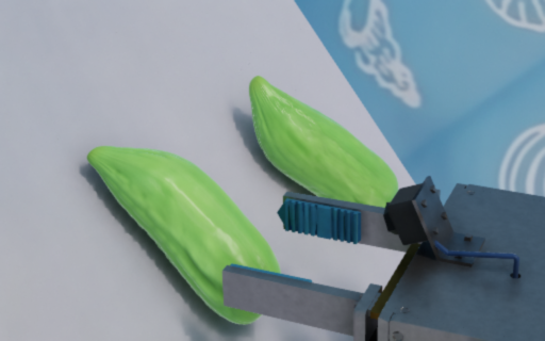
Depth estimate for the spot at (170, 122), please. Report lengths in metres.
=> 0.797 m
Guess how far the green bitter melon located at (178, 223) is from the lens. Report lengths in metres.
=> 0.697 m
Is the camera more than 1 m away from the spot at (466, 327)?
=> no
Estimate the camera's range to the spot at (452, 215). Report lengths in metres.
=> 0.685 m
Along the viewing direction, how far away is the spot at (100, 212), in metres?
=> 0.712 m
What's the depth of the spot at (412, 232) in this frame, in metres?
=> 0.646 m
Is the separation between the spot at (207, 180) and the camera under 1 m?
=> yes
Along the viewing direction, how far away is the spot at (270, 306), in metres?
=> 0.659 m
